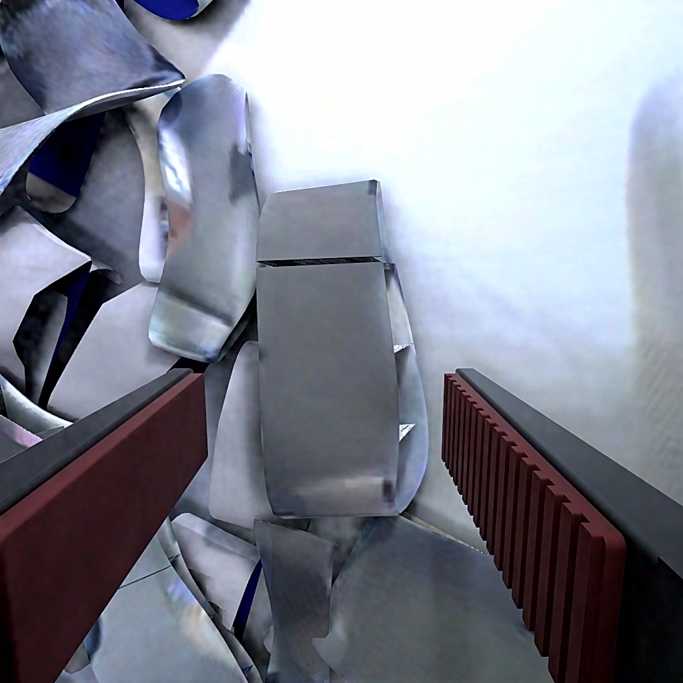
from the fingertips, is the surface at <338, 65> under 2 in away No.
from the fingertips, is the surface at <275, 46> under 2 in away No.
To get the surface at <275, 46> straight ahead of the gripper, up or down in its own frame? Up.
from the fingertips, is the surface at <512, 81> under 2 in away No.
